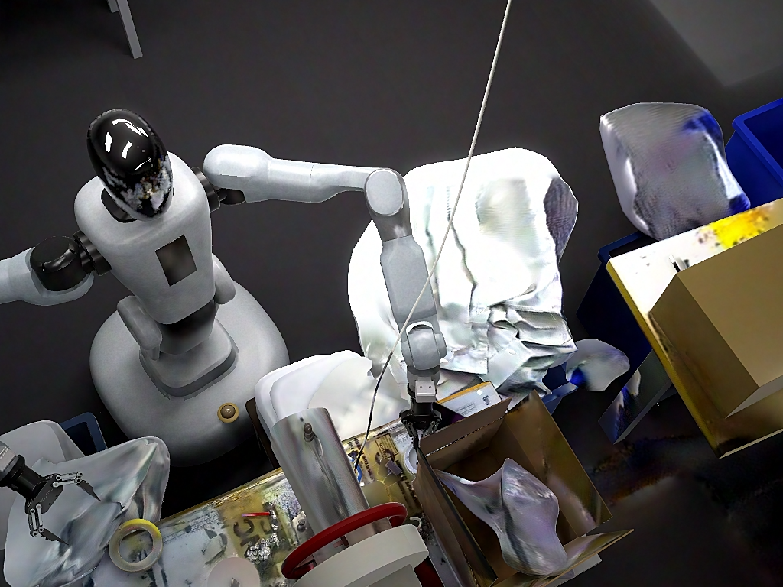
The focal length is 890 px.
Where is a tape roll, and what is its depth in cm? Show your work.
Pixel: (157, 550)
Endpoints: (116, 565), (155, 526)
Size in the image = sqrt((155 - 116)^2 + (565 - 526)^2) = 55 px
Physical size ≈ 11.5 cm
Depth = focal length * physical size / size in the image = 890 * 11.5 / 55 = 186.1 cm
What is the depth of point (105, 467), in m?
1.980
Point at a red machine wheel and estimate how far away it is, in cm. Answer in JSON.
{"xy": [303, 554], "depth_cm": 157.7}
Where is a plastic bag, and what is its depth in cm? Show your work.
Pixel: (508, 506)
Endpoints: (487, 524), (541, 482)
Size in the image = sqrt((541 - 487)^2 + (524 - 482)^2) = 68 px
Physical size ≈ 14.2 cm
Depth = focal length * physical size / size in the image = 890 * 14.2 / 68 = 185.9 cm
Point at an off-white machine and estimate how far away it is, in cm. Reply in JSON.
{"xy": [316, 474], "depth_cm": 171.0}
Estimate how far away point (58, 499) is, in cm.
195.2
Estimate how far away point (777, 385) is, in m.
2.150
